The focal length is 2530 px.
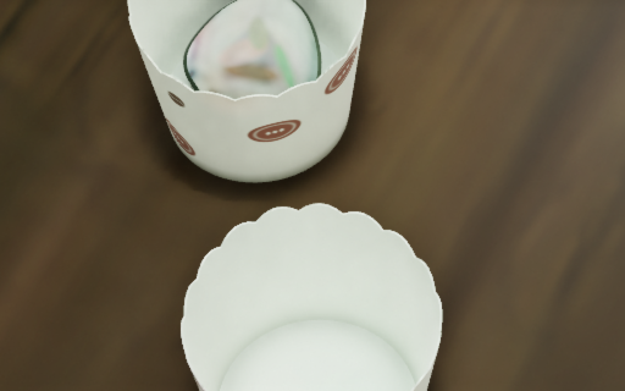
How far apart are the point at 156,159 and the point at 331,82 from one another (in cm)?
6.0

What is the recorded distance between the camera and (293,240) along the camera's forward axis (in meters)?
0.599

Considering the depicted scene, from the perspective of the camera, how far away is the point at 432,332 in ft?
1.918

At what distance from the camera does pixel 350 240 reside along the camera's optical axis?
597mm

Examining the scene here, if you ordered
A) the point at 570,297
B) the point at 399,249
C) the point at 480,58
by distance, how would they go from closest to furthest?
1. the point at 399,249
2. the point at 570,297
3. the point at 480,58

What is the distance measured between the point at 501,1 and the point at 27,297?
0.153 metres

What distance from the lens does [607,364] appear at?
616mm

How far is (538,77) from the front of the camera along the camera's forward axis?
0.667 metres

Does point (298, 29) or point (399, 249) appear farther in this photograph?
point (298, 29)

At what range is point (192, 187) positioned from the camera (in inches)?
25.68

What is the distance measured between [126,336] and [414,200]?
8.2cm

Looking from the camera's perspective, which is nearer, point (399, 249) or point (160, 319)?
point (399, 249)

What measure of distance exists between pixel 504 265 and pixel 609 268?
26 mm

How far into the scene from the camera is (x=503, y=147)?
0.655 m

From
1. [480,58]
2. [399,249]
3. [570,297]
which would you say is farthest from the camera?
[480,58]

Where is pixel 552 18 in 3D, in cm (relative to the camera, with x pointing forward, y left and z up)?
(67.8, -6.4, 4.7)

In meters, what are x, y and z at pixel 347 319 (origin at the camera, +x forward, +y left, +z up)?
(0.619, -0.009, -0.030)

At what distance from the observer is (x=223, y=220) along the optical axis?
0.646 meters

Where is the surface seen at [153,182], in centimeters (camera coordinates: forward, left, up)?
(65.4, 4.1, 0.3)

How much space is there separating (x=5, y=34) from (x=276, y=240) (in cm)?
12.7

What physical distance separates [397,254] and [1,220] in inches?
4.57

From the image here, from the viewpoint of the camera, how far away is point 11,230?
647 mm

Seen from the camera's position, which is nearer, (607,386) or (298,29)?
(607,386)
